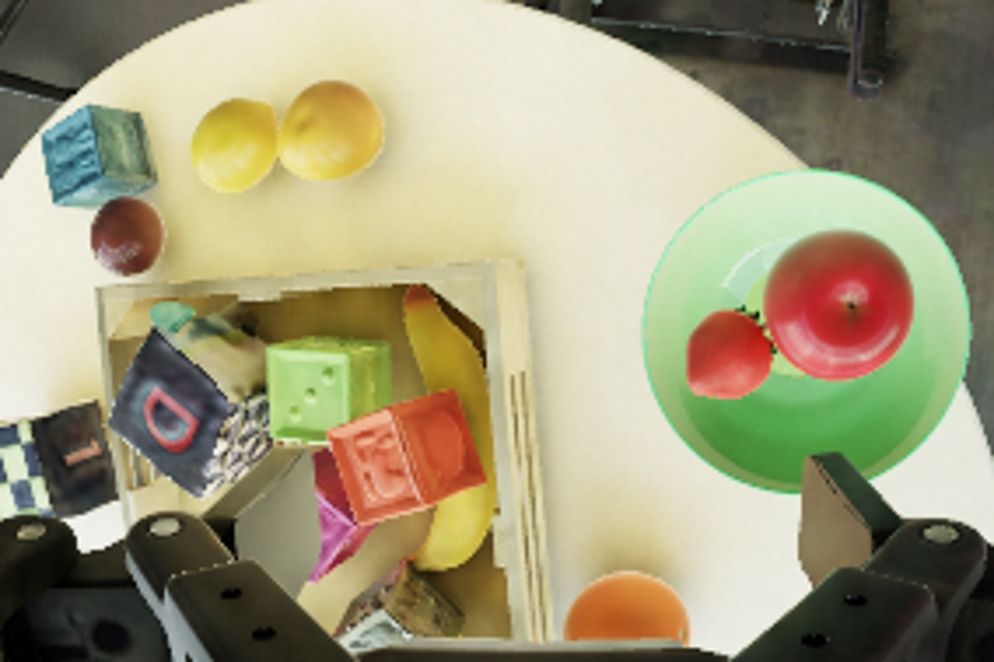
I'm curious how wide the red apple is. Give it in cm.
7.4
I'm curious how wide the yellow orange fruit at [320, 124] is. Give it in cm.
6.3
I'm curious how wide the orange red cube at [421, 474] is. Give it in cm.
7.4
